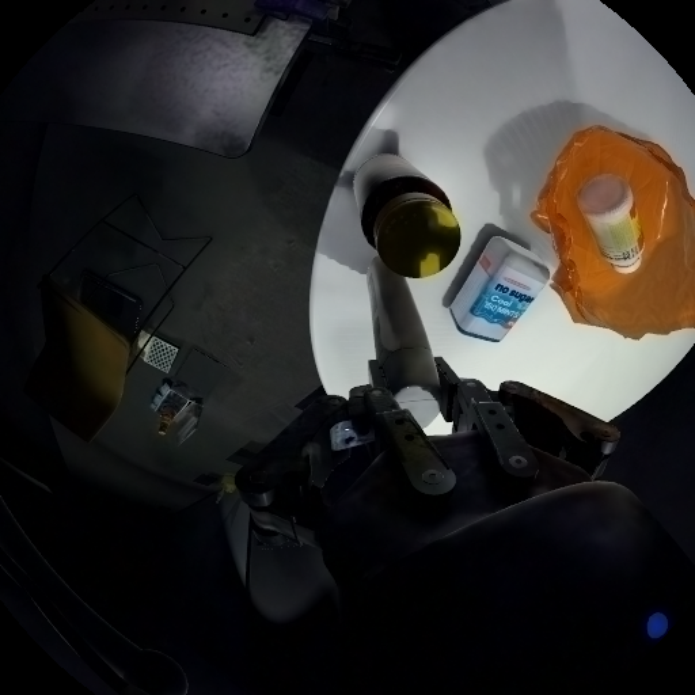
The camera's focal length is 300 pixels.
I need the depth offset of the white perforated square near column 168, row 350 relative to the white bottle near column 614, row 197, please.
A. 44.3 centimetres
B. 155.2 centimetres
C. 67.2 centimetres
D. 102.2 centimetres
B.
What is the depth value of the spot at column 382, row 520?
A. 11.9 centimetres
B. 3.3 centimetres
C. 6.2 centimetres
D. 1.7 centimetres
C.
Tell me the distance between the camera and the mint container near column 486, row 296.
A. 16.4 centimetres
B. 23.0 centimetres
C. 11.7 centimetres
B.
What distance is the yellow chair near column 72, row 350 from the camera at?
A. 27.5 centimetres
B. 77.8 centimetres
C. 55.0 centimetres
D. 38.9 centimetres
B.
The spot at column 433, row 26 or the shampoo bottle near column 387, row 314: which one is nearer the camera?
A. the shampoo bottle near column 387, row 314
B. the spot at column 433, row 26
A.
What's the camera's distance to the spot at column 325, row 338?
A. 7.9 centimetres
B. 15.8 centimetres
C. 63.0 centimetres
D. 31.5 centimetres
D.
